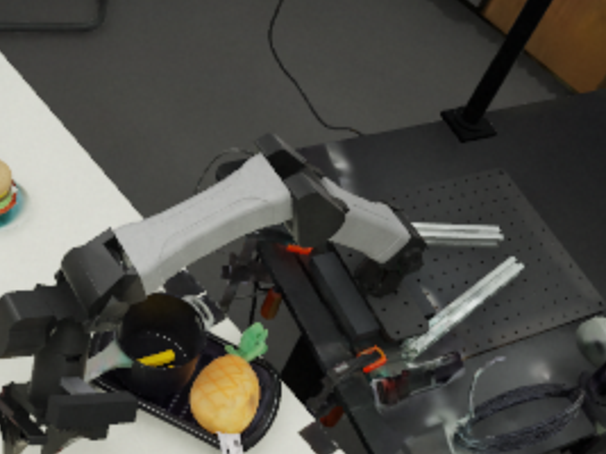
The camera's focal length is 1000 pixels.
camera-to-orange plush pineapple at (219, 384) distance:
4 feet.
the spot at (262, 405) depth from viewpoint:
4 feet.
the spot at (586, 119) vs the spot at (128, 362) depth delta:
2 feet.
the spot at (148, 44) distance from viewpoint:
10 feet.
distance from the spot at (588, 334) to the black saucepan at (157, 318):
2 feet.
